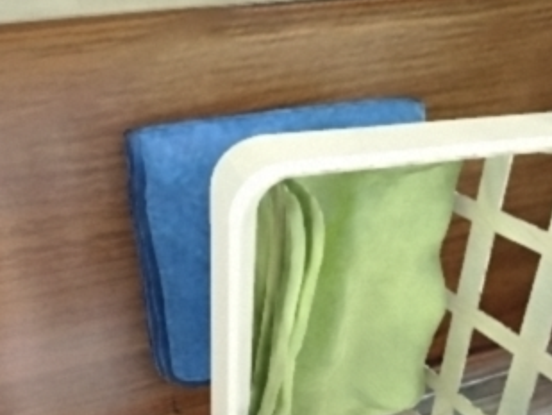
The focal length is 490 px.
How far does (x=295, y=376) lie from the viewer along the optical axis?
14.9 centimetres

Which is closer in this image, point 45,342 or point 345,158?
point 345,158

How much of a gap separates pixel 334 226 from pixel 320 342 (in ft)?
0.114

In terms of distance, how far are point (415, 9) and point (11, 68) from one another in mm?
129

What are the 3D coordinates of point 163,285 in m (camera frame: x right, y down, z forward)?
(-0.038, 0.026, 0.166)

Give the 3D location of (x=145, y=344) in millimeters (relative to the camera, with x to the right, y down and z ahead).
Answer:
(-49, 50, 184)

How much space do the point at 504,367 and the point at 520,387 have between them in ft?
0.375

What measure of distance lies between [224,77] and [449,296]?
9.4cm

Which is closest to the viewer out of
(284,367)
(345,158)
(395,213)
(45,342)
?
(345,158)

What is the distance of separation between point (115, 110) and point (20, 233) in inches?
1.96

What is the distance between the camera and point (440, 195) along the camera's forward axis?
0.138m

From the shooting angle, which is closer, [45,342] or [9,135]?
[9,135]

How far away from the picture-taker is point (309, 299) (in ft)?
0.258

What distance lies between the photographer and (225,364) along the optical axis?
0.221ft

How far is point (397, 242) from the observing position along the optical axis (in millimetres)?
138

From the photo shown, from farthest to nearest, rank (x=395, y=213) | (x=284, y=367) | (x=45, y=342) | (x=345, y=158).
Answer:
(x=45, y=342) → (x=395, y=213) → (x=284, y=367) → (x=345, y=158)

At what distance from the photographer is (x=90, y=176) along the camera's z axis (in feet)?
0.488

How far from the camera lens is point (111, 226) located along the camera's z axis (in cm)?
15.9

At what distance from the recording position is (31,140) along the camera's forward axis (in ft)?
0.451

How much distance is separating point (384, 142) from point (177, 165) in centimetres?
9.6

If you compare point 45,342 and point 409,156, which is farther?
point 45,342

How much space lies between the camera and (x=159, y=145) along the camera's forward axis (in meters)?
0.144

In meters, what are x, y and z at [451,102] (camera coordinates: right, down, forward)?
(0.064, -0.039, 0.186)
